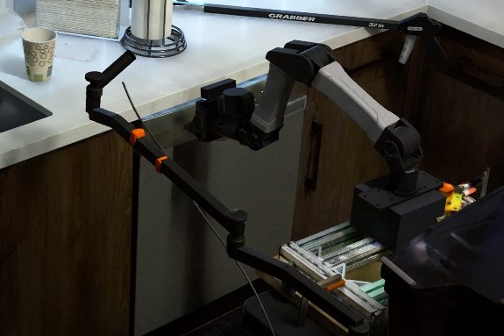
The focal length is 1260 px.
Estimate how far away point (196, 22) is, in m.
3.436
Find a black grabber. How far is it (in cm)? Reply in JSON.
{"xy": [415, 27], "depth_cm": 346.7}
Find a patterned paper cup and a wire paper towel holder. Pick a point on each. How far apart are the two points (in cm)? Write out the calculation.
Patterned paper cup: pixel (39, 66), depth ≈ 301.6 cm
Wire paper towel holder: pixel (183, 40), depth ≈ 327.3 cm
Difference across the image ≈ 34.7 cm
Depth difference = 327.3 - 301.6 = 25.7 cm
Total distance = √(difference across the image² + depth difference²) = √(34.7² + 25.7²) = 43.2 cm
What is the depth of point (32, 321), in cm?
302.8
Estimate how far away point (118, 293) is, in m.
3.208
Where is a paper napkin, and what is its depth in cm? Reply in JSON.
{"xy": [74, 52], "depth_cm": 320.7}
